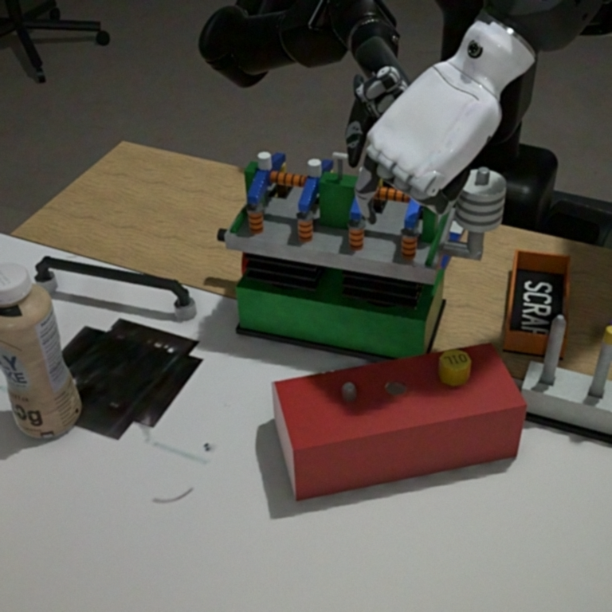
Input: What's the camera's distance to the bent black rod at (x=45, y=280)? Round it.
Output: about 100 cm
Input: Looking at this photo, is the cover at (x=337, y=433) or the engine at (x=326, y=275) farther from where the picture was taken?
Output: the engine
Input: Camera distance of the spot at pixel (x=455, y=307)? Round it.
Output: about 97 cm
Input: What's the range from the camera to the spot at pixel (x=363, y=488)? Round it.
Output: about 78 cm
Input: Does the spot at pixel (x=404, y=382) or the spot at pixel (x=288, y=132) sit farther from the camera?
Output: the spot at pixel (x=288, y=132)
